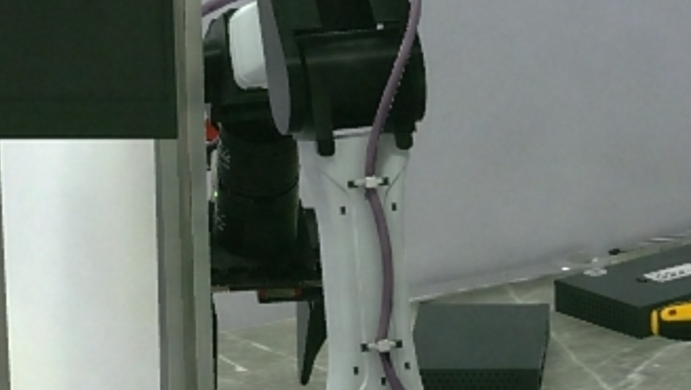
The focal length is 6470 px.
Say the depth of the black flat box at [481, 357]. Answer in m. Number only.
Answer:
4.74
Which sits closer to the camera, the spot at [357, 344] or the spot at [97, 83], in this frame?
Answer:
spot at [97, 83]
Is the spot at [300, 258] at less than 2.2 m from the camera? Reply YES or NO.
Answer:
NO
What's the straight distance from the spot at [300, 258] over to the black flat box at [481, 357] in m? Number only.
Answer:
0.33
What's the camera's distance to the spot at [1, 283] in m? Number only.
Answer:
3.65
